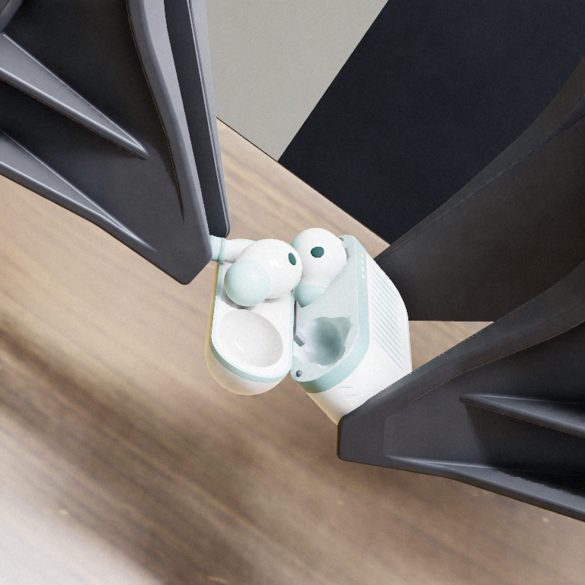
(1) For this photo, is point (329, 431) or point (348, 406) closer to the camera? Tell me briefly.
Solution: Looks like point (348, 406).
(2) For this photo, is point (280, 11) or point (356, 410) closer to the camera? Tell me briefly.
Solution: Looks like point (356, 410).
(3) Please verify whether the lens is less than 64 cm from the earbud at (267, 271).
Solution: yes
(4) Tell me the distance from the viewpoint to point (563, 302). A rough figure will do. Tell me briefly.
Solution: Roughly 33 cm.
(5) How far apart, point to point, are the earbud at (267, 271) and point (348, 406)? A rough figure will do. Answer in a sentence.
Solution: I get 4 cm.
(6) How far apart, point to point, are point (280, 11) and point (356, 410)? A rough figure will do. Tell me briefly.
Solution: 143 cm or so.
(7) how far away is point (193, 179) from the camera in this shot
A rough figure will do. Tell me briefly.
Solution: Estimated at 37 cm.
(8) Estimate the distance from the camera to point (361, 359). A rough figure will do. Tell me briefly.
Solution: Looks like 36 cm.
